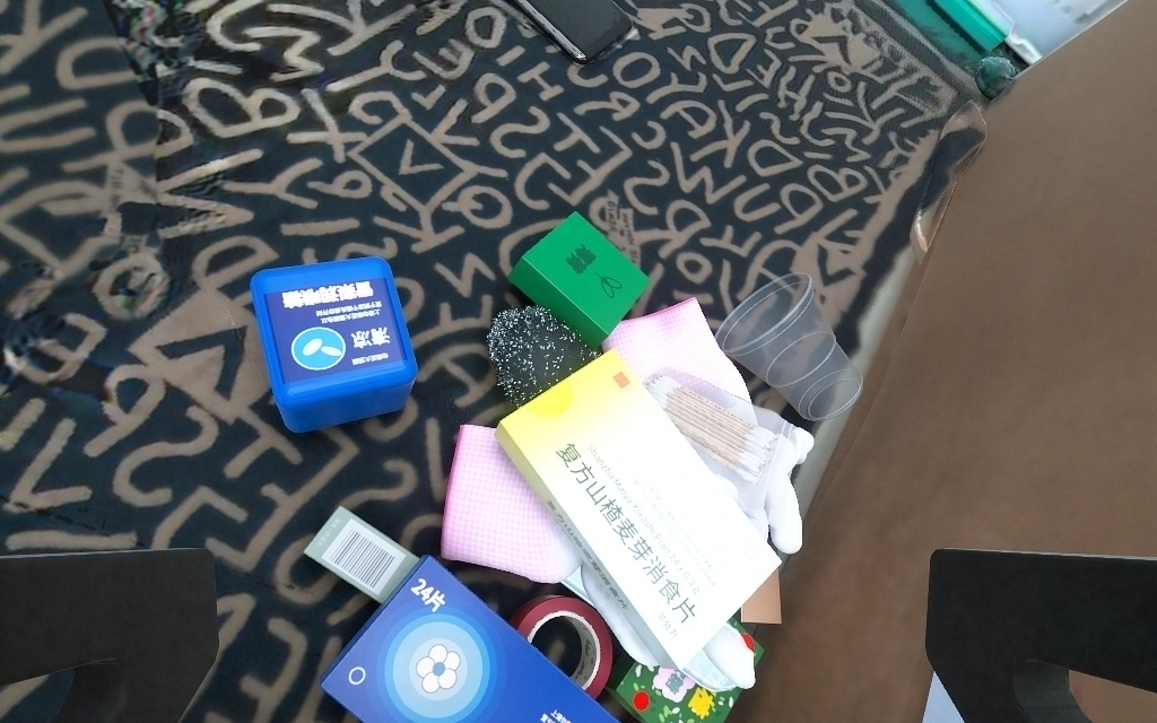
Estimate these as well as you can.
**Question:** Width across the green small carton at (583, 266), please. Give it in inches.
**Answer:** 2.3

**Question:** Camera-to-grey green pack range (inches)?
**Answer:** 9.3

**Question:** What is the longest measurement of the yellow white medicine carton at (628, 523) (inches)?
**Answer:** 4.6

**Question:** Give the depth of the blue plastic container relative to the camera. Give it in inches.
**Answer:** 8.7

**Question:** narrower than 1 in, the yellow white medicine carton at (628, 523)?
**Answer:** No.

